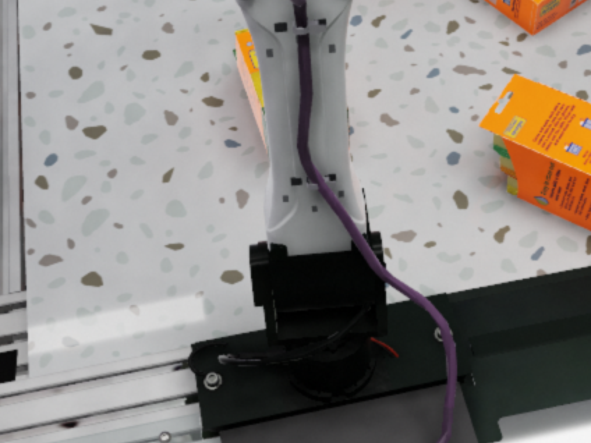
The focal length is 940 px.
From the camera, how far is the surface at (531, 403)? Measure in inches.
27.3 inches
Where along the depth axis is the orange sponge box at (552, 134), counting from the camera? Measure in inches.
29.8 inches
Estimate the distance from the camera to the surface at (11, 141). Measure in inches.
35.3 inches
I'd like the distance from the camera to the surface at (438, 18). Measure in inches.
36.9 inches
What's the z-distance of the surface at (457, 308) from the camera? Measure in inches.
29.4 inches
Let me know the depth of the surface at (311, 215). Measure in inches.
22.2 inches
